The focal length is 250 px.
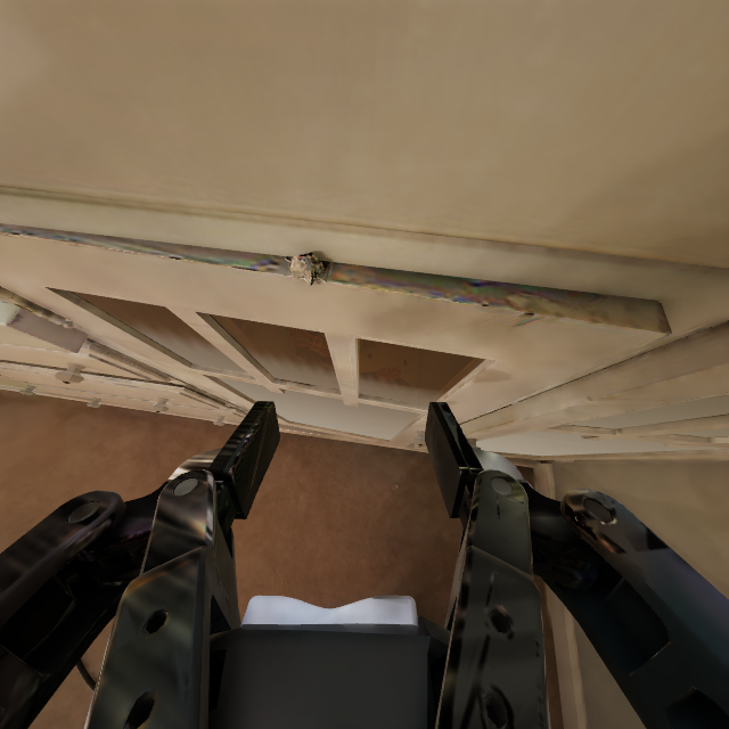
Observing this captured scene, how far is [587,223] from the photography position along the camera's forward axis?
74mm

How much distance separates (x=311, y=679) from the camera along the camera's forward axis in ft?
0.117

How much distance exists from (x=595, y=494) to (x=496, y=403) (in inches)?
9.11

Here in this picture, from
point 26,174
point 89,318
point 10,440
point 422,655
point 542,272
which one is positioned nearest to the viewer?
point 422,655

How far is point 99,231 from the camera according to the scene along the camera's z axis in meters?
0.140

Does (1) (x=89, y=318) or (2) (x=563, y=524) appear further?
(1) (x=89, y=318)

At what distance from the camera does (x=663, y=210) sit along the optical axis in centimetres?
6.8

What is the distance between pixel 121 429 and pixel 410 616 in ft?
4.778

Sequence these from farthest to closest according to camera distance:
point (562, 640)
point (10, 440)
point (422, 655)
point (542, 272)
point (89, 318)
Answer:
point (10, 440)
point (562, 640)
point (89, 318)
point (542, 272)
point (422, 655)

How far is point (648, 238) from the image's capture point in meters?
0.076

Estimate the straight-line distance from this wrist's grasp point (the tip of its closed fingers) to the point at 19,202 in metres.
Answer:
0.204

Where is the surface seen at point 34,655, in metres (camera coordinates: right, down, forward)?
(-0.068, 0.060, 0.050)

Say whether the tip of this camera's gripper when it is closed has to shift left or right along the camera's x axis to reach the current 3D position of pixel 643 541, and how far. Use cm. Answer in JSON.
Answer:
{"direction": "right", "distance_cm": 6.2}

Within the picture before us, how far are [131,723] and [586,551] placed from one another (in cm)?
8.1

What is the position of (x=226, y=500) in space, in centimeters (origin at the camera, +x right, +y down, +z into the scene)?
(-4.0, 3.9, 7.1)

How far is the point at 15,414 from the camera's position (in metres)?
1.057

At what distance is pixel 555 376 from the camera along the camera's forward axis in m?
0.189

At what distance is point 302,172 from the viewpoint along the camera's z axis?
0.072 metres

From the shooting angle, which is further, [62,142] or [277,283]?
[277,283]

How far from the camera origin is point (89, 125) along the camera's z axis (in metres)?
0.069

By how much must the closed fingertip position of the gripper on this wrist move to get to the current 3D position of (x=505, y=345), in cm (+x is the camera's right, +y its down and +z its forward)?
(9.8, -3.4, 4.7)

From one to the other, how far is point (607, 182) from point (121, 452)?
58.06 inches

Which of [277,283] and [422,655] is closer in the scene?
[422,655]

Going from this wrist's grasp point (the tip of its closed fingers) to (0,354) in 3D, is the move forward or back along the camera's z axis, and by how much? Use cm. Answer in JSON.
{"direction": "forward", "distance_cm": 30.2}

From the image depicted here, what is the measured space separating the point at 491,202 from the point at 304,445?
1.066 metres

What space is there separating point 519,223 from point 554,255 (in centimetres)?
5.4

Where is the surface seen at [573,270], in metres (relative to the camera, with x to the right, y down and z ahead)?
(0.102, -0.046, 0.120)
